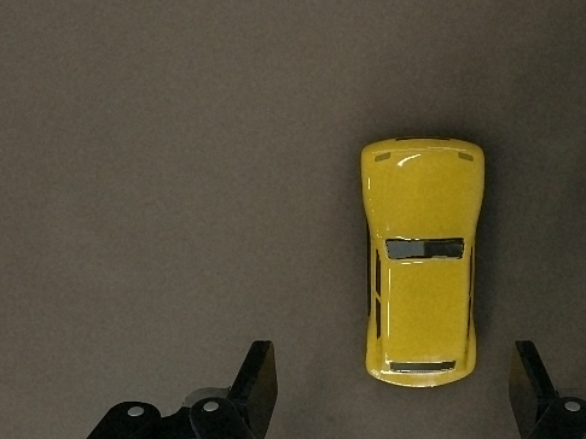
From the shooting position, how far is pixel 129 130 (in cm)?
23.7

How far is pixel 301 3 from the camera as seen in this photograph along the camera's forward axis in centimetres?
21.0

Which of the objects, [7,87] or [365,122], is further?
[7,87]

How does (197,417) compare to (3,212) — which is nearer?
(197,417)

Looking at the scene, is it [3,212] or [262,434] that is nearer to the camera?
[262,434]

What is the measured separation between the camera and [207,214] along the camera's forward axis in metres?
0.241

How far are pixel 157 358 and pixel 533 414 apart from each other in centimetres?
18.8

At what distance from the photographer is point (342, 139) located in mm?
222

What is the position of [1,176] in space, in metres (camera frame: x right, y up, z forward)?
(-0.149, 0.017, 0.256)

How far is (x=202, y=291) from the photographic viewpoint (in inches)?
9.88

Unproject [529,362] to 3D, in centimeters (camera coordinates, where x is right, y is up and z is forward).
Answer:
(6.6, -4.3, 14.5)

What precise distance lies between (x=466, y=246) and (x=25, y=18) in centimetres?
22.2

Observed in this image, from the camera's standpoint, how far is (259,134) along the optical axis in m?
0.227

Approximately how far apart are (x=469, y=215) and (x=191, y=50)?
0.431 feet

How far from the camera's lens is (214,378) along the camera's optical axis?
0.263 m

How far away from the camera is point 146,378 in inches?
10.64

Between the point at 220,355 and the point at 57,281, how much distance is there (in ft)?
0.296
